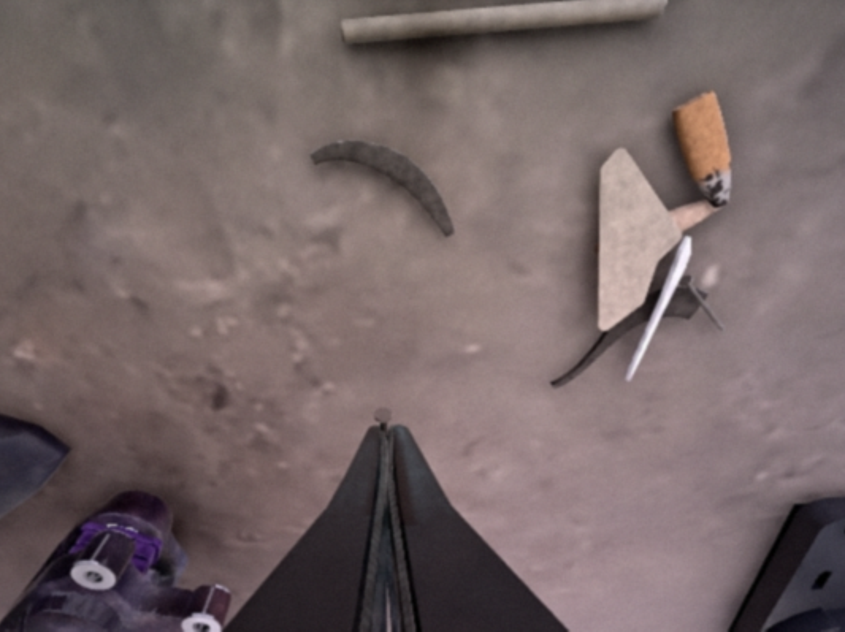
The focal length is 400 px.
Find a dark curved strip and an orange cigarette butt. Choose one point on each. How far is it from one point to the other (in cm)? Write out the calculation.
Dark curved strip: pixel (360, 152), depth ≈ 11.7 cm
Orange cigarette butt: pixel (704, 132), depth ≈ 11.1 cm
Offset in the image plane ≈ 9.6 cm
Depth offset = 11.7 − 11.1 = 0.6 cm
Straight-line distance = √(offset in the image plane² + depth offset²) = √(9.6² + 0.6²) = 9.6 cm
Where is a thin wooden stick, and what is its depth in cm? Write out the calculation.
Position in the image: (590, 10)
Edges: (341, 31), (665, 5)
Size in the image = √((665 − 341)² + (31 − 5)²) = 325 px
Actual size ≈ 8.2 cm
Distance = focal length × actual size ÷ size in the image = 400 × 8.2 ÷ 325 = 10.1 cm
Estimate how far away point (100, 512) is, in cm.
17.0
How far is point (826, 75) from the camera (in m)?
0.11
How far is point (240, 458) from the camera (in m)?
0.18
